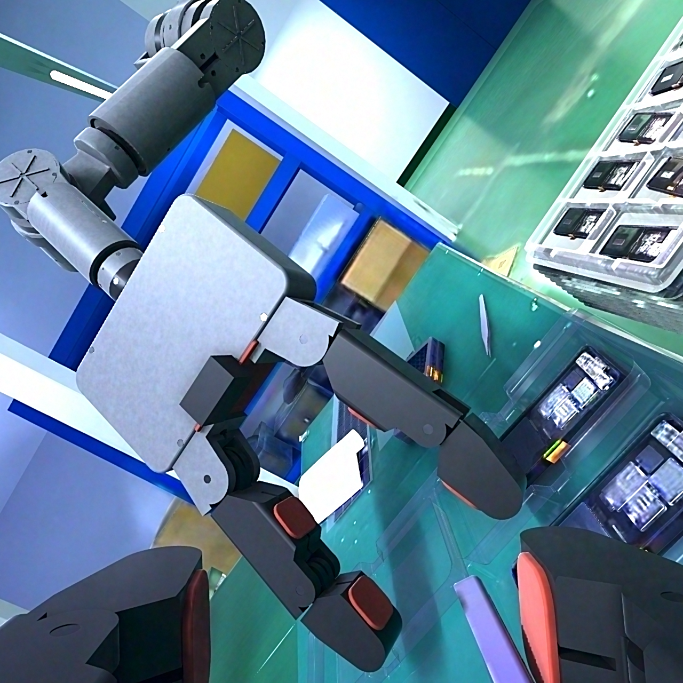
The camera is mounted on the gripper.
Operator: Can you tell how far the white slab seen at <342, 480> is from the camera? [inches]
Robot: 24.6
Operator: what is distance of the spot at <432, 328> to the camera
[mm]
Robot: 680
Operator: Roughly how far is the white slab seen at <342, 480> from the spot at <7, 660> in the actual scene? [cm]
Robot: 53.9
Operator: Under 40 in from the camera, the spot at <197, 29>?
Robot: Yes.
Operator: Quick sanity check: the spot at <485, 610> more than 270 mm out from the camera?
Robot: No.
